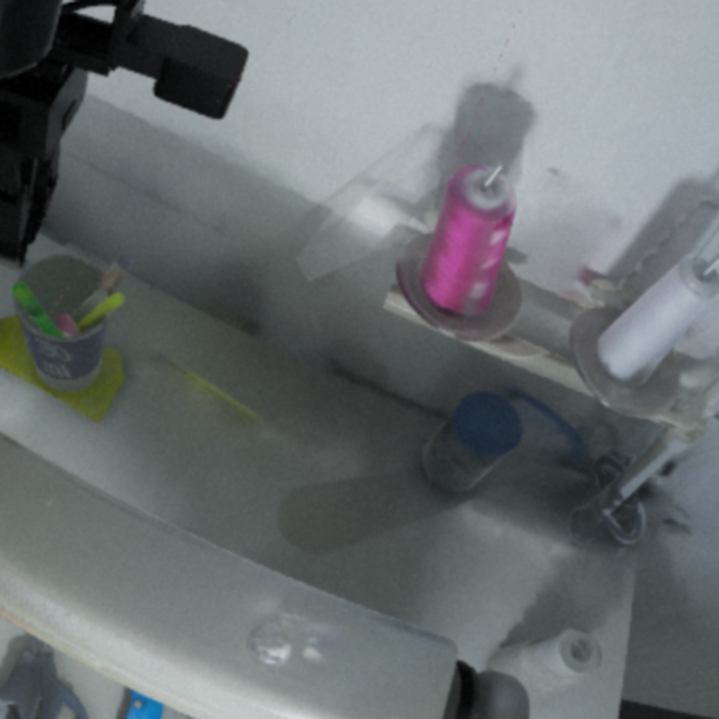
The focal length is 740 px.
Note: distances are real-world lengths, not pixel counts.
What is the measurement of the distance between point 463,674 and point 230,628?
133mm

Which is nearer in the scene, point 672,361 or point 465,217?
point 465,217

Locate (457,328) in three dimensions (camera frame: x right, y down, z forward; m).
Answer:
(0.068, -0.022, 0.509)

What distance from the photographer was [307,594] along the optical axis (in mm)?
384

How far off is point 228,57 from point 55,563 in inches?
11.55

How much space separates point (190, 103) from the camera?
1.287 feet

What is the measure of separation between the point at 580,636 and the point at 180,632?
1.031 feet

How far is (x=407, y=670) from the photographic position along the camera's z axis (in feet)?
1.23

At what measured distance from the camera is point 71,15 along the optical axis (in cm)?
38.6

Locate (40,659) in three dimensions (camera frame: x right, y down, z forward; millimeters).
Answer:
(-242, 231, 494)

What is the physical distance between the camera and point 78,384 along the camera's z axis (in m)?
0.62

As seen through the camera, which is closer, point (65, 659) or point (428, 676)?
point (428, 676)

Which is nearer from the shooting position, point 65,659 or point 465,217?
point 465,217

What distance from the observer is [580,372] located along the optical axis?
1.637 ft

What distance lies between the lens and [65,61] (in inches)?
14.68

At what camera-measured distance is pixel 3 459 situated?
1.216 feet

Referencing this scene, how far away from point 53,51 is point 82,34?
3.4 cm
